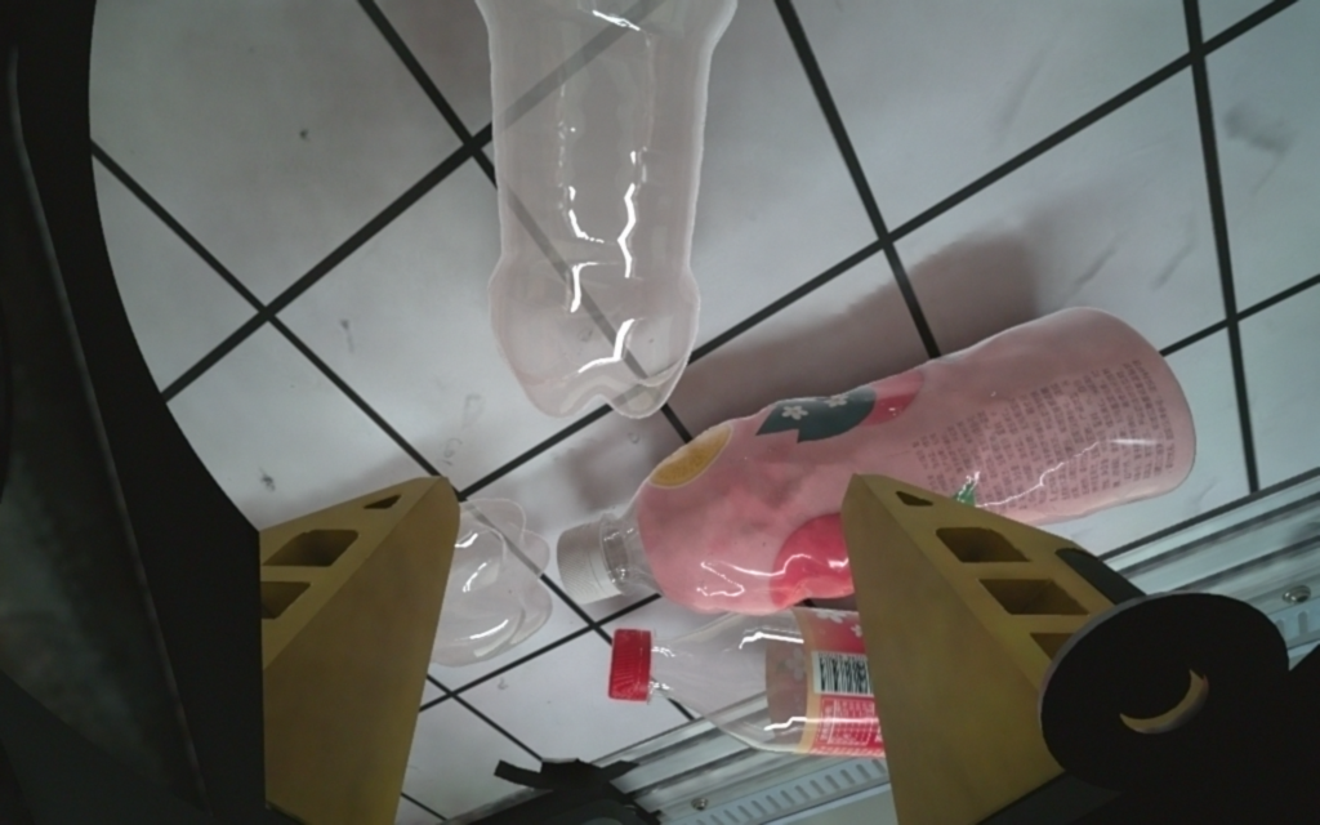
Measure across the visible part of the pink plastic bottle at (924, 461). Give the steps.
Real span ~ 18.6 cm
Edges: (591, 567), (1178, 381)
Span in the image = sqrt((1178 - 591)**2 + (567 - 381)**2) = 616 px
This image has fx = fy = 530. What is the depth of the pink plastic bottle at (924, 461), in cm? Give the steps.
Distance from the camera = focal length * real span / span in the image = 530 * 18.6 / 616 = 16.0 cm
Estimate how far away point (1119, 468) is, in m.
0.150
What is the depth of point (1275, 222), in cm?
18.4
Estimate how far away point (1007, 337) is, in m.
0.168
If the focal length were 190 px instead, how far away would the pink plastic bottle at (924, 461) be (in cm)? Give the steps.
Distance from the camera = focal length * real span / span in the image = 190 * 18.6 / 616 = 5.7 cm
